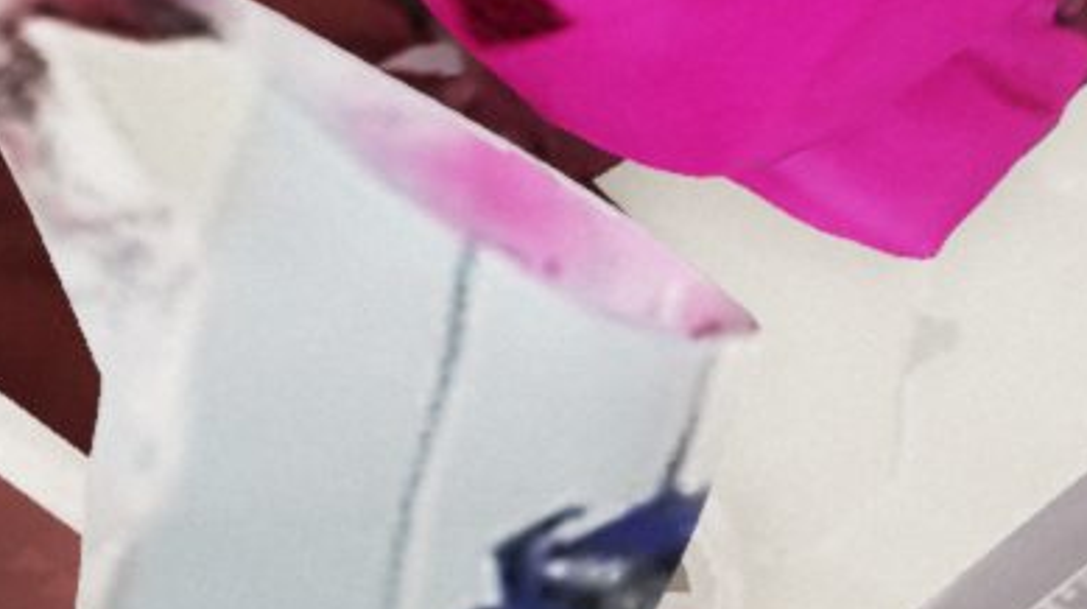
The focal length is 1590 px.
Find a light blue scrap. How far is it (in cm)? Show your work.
Pixel: (328, 289)
Opposite edges: (98, 414), (712, 279)
Span in pixels = sqrt((712 - 98)^2 + (414 - 279)^2) = 629 px
Actual span: about 3.8 cm
Distance from the camera = focal length * actual span / span in pixels = 1590 * 3.8 / 629 = 9.6 cm
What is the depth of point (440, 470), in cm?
9.9
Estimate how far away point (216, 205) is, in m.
0.092
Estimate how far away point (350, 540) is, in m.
0.101
